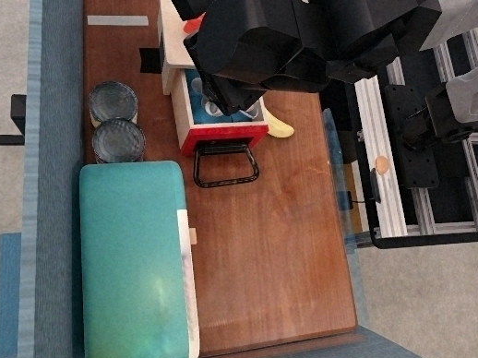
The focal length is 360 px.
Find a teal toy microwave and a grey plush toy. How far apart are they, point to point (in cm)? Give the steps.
Teal toy microwave: at (161, 314), depth ≈ 35.2 cm
Grey plush toy: at (210, 106), depth ≈ 47.8 cm
Gap in the image plane ≈ 23.3 cm
Depth gap = 47.8 - 35.2 = 12.6 cm
Total distance = √(gap in the image plane² + depth gap²) = √(23.3² + 12.6²) = 26.5 cm
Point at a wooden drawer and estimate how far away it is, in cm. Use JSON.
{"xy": [210, 136], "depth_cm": 49.3}
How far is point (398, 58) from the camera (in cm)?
72.0
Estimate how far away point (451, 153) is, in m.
0.703
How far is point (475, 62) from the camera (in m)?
0.789
